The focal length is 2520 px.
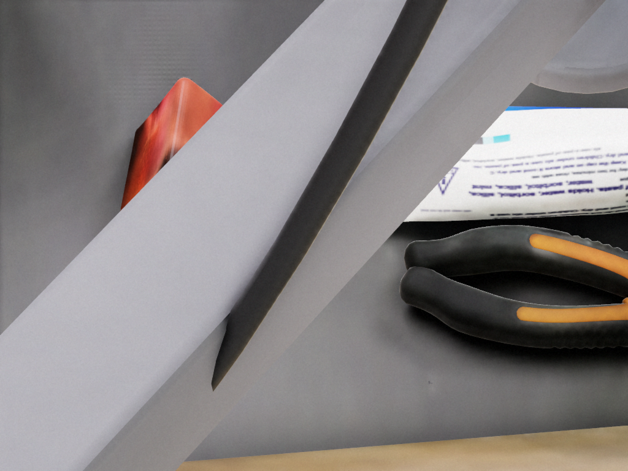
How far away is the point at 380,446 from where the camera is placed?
80.3 cm

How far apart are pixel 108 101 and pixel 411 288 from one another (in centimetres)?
13.9

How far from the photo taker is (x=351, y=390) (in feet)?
2.81

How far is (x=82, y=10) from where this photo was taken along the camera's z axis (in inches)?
36.61

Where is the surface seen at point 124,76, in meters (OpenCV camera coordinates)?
(-0.069, -0.058, 0.916)

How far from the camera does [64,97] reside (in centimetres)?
91.3

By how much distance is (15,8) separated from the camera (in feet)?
3.06

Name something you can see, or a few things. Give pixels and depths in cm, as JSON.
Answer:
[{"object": "pliers", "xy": [511, 324], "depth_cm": 84.7}]

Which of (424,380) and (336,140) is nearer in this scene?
(336,140)

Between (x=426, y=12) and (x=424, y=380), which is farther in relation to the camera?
(x=424, y=380)

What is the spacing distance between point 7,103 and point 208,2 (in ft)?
0.27

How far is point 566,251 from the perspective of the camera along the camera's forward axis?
858mm

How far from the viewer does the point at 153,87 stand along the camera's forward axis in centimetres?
91.3

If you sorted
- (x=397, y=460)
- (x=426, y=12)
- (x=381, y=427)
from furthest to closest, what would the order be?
(x=381, y=427) > (x=397, y=460) > (x=426, y=12)

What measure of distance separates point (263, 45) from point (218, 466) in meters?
0.19

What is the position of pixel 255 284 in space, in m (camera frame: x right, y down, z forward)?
(-0.008, 0.007, 0.354)

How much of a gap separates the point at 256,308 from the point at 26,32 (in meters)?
0.58

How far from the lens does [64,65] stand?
91.9 centimetres
